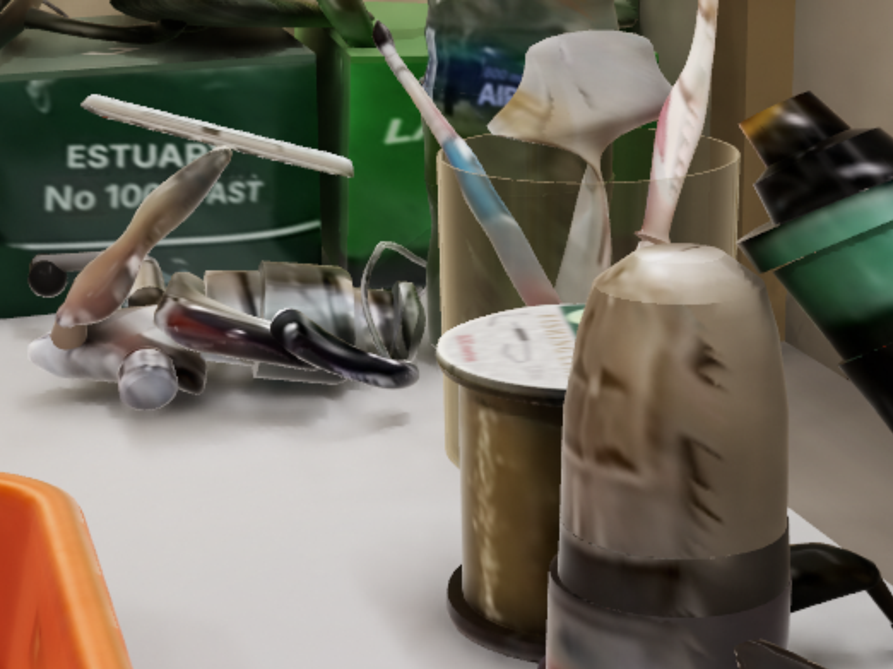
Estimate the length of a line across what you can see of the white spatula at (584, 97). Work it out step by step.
Physical size ≈ 3.8 cm
Edges: (558, 148), (621, 30)
Apparent size = √((621 − 558)² + (148 − 30)²) = 134 px
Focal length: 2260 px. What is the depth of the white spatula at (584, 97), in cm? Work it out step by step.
Depth = focal length × physical size ÷ apparent size = 2260 × 3.8 ÷ 134 = 64.1 cm
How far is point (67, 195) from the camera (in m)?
0.812
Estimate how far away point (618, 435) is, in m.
0.442
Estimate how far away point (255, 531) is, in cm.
60.4
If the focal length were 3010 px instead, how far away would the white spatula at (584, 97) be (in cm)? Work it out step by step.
Depth = focal length × physical size ÷ apparent size = 3010 × 3.8 ÷ 134 = 85.4 cm
